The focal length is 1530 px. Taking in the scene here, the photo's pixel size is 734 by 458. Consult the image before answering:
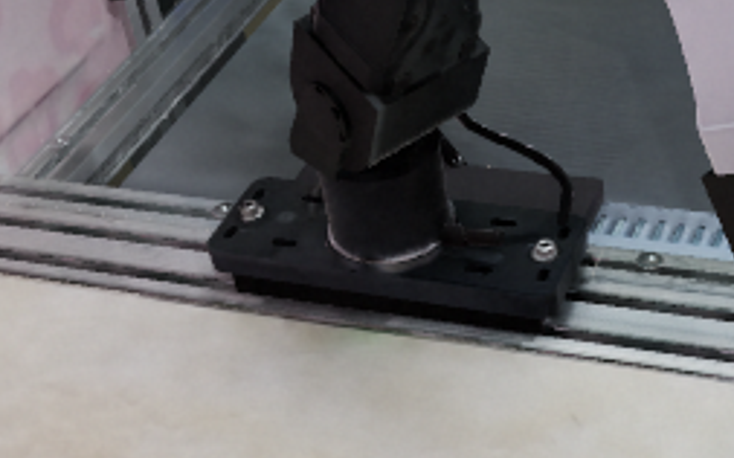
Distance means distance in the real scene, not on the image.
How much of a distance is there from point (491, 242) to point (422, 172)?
0.170 feet

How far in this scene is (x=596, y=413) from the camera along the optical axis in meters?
0.726

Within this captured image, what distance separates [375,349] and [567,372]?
102mm

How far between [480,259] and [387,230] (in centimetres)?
5.2

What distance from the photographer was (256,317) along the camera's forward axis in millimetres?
828

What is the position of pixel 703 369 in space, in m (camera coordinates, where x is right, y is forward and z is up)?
(0.163, 0.737, -0.068)

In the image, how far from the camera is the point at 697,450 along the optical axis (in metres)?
0.695

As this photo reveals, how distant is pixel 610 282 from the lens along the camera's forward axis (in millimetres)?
803

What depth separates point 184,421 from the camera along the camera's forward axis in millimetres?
769

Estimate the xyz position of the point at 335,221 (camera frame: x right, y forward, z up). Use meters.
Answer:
(-0.016, 0.800, 0.004)

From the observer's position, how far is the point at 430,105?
0.725 metres

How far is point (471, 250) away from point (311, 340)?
0.315 feet

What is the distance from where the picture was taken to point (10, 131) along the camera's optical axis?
1042 mm

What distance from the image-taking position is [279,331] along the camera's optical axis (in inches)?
32.09

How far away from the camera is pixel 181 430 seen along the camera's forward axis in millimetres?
764

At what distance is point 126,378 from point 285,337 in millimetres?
86

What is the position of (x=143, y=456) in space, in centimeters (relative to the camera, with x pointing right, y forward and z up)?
(-11.0, 75.3, -11.2)
